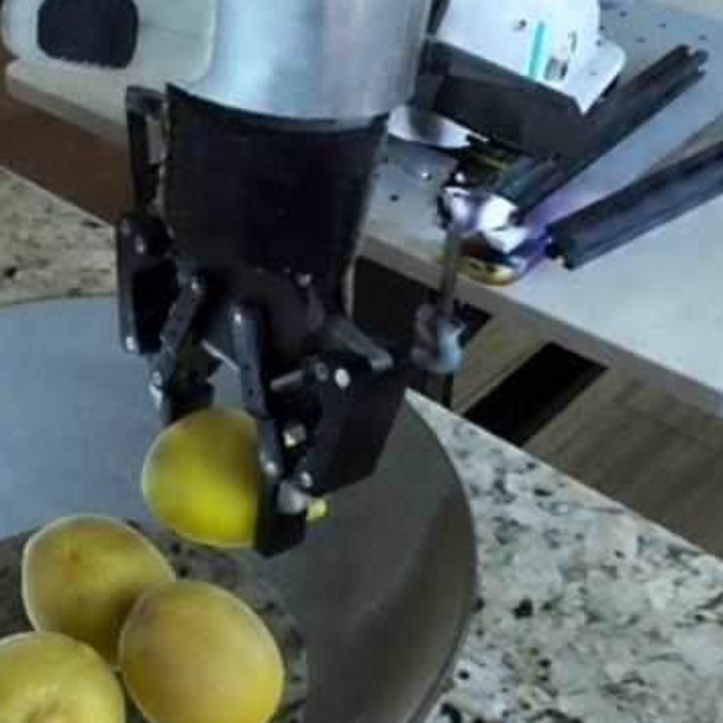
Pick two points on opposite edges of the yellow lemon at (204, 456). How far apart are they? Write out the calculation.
True span ≈ 5.1 cm
Opposite edges: (193, 538), (211, 408)
Apparent span = √((211 − 193)² + (538 − 408)²) = 131 px
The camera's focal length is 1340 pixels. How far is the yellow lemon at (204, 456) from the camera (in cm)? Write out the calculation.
Distance from the camera = focal length × true span ÷ apparent span = 1340 × 5.1 ÷ 131 = 52.2 cm
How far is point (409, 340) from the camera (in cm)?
110.9
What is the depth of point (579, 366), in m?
1.45
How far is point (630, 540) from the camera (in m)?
0.62
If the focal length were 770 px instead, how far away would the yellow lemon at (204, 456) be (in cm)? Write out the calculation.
Distance from the camera = focal length × true span ÷ apparent span = 770 × 5.1 ÷ 131 = 30.0 cm
